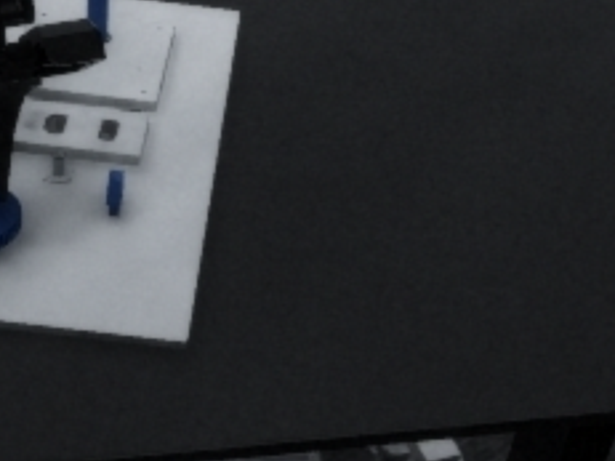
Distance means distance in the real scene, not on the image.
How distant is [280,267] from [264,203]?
64 millimetres

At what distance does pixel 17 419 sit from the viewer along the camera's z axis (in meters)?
0.672

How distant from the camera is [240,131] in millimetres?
900

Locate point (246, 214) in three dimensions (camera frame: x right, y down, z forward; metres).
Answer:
(-0.040, -0.011, 0.829)

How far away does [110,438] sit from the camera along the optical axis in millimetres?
670

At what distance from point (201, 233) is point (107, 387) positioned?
0.139 metres

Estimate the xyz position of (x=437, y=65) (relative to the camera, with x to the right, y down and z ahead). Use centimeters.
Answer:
(10.5, -13.2, 100.4)

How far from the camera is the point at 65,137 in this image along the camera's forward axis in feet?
2.772

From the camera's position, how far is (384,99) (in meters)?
0.956

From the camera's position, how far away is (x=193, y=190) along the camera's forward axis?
2.728ft

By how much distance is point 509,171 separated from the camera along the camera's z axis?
0.903m

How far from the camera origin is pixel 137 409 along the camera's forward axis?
0.688 m

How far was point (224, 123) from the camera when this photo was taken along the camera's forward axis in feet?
2.971

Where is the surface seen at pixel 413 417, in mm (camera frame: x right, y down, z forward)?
(59, 104, 709)
